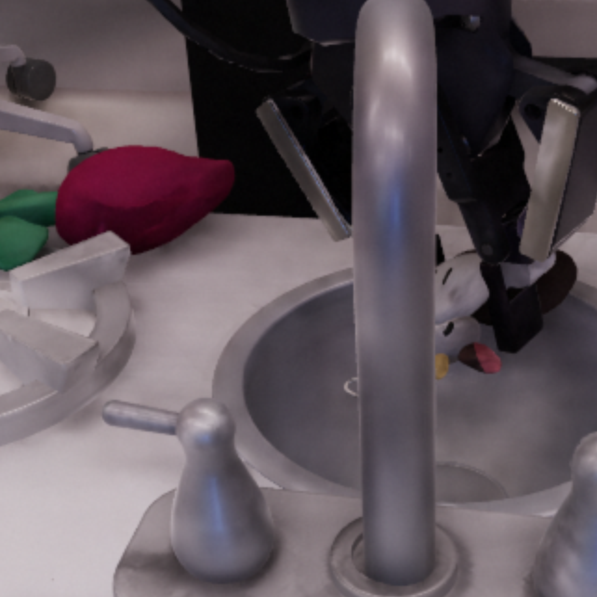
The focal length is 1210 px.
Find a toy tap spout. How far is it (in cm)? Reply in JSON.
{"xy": [397, 551], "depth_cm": 31.2}
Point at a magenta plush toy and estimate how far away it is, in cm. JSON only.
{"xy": [125, 194], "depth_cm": 50.7}
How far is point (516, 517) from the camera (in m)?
0.342
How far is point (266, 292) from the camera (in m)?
0.494
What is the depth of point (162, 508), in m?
0.358
